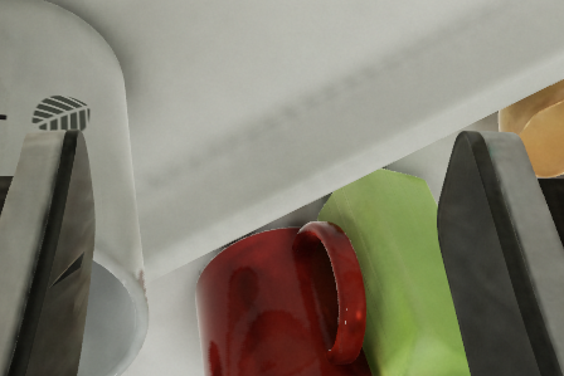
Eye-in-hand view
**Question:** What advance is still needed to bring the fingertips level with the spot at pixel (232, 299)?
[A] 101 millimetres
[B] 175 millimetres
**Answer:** A

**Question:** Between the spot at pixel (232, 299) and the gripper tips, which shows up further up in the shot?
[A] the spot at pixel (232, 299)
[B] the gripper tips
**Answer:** B

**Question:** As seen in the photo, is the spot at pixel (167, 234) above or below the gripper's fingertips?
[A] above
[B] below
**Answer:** B

